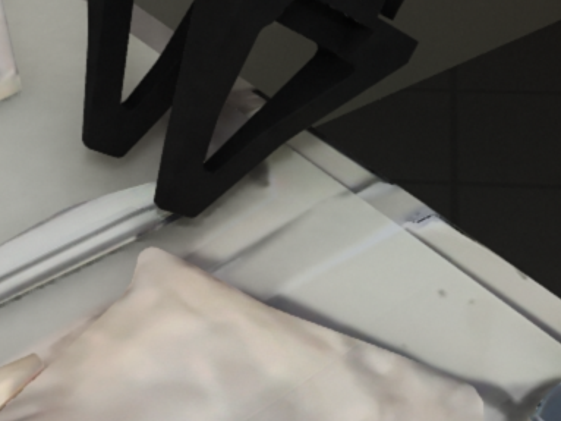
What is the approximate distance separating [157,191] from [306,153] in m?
0.08

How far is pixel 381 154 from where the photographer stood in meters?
1.93

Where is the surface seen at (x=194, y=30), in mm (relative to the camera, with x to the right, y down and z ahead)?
(-22, -45, 261)

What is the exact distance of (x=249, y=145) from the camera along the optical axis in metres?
0.29

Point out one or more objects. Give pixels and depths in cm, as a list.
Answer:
- white utility knife [54, 241]: 29.1 cm

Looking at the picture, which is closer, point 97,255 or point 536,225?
point 97,255

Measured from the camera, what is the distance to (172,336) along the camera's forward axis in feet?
0.81

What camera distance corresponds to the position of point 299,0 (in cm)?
26.4

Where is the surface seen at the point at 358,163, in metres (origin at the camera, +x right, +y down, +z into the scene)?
(0.025, -0.015, 0.342)

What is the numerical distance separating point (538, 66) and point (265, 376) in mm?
2025

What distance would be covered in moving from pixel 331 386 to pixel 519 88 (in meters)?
1.93

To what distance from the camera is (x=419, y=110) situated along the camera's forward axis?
204.6 centimetres

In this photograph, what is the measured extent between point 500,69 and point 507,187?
0.42m

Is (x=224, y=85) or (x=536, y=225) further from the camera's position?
(x=536, y=225)

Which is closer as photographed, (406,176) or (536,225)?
(536,225)

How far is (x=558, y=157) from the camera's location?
189.0 centimetres

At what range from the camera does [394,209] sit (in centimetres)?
32.1

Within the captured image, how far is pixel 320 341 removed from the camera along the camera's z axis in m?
0.25
